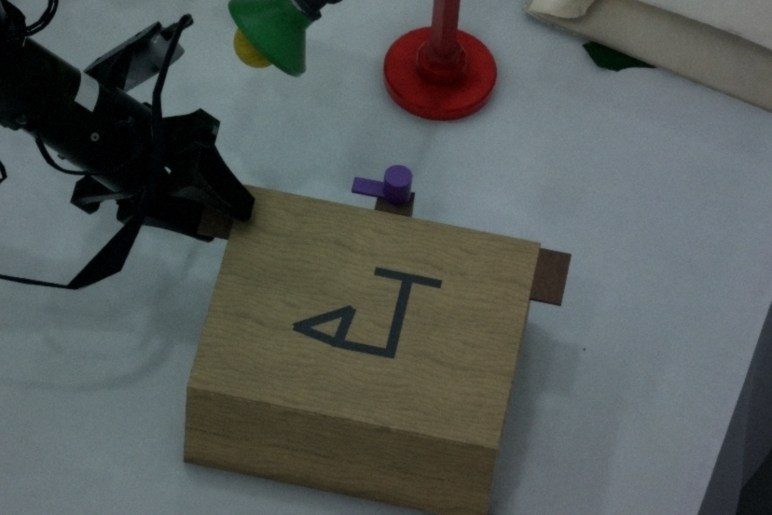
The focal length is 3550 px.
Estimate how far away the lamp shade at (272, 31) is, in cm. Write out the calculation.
Physical size ≈ 4.4 cm
Endpoints: (255, 47), (298, 9)
Apparent size = √((298 - 255)² + (47 - 9)²) = 57 px
Depth = focal length × physical size / apparent size = 3550 × 4.4 / 57 = 274.0 cm
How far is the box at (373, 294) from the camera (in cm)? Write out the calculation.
Physical size ≈ 23.9 cm
Endpoints: (333, 492), (400, 165)
Apparent size = √((400 - 333)² + (492 - 165)²) = 334 px
Depth = focal length × physical size / apparent size = 3550 × 23.9 / 334 = 254.0 cm
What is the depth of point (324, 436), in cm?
245.6
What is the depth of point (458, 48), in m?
2.72
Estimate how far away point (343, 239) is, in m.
2.53
